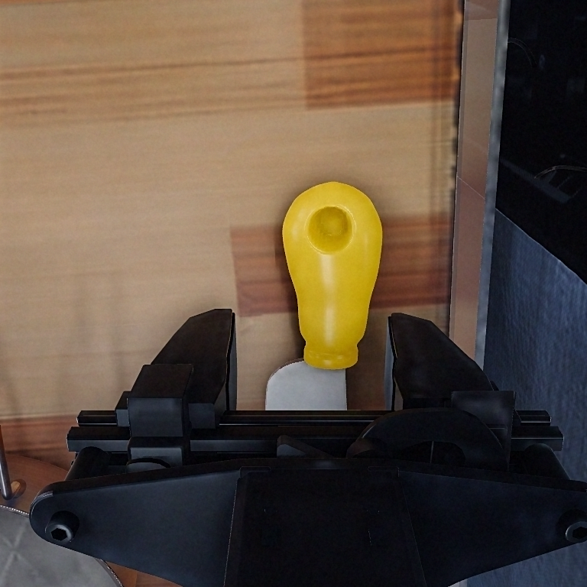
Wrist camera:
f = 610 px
Which way should the end effector shift to line up with point (16,549), left or right? Tell me briefly.
Answer:
Left, as far as I can tell.
How far must the jaws travel forward to reach the level of point (111,580)? (in metres) A rough figure will do. Tell me briefly.
Answer:
0.02 m.
Where's point (111,580) relative to the claw, left or right? Tell me briefly.
Answer:
Going by the photo, left.
How distant is point (340,220) from the gripper fingertips? (in metres) A rough figure will do. Tell me briefly.
Answer:
Close to 0.04 m.
How far forward must the end effector still travel before its fingertips come level with point (16,549)? (in metres) A rough figure will do. Tell me briefly.
Answer:
About 0.02 m, forward only.
